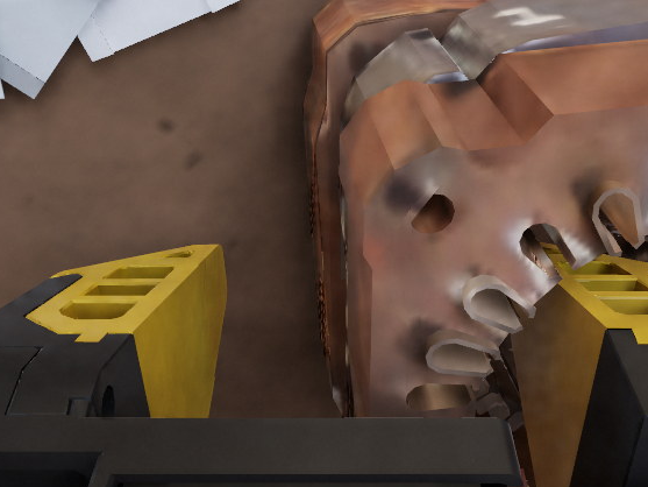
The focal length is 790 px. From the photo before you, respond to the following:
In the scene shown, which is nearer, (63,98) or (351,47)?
(351,47)

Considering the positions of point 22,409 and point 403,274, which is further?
point 403,274

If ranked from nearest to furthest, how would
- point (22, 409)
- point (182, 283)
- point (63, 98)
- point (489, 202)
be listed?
point (22, 409), point (489, 202), point (182, 283), point (63, 98)

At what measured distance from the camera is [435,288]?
126 mm

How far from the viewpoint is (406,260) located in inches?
4.80

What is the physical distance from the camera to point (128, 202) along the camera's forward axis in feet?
0.63

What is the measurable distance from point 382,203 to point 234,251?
94 mm

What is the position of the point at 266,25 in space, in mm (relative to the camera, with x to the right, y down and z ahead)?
(-12, -48, 173)

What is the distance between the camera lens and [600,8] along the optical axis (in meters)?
0.14

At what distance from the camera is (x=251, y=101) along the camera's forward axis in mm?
182

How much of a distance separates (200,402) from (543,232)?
0.11m

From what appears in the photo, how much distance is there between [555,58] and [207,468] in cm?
8.5

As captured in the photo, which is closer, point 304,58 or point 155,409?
point 155,409

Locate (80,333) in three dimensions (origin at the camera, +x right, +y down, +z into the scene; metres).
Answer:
(-0.035, 0.013, 0.116)

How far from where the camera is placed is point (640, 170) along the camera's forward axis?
0.12 m

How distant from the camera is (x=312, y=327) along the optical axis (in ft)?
0.72

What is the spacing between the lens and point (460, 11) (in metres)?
0.15

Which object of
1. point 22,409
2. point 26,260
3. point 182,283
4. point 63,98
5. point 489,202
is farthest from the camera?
point 26,260

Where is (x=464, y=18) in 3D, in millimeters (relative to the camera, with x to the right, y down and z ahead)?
(27, -43, 149)

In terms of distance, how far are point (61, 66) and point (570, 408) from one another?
12.4cm

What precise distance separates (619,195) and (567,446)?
44 millimetres

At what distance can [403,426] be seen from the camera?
0.09 m

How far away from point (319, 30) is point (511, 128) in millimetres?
61
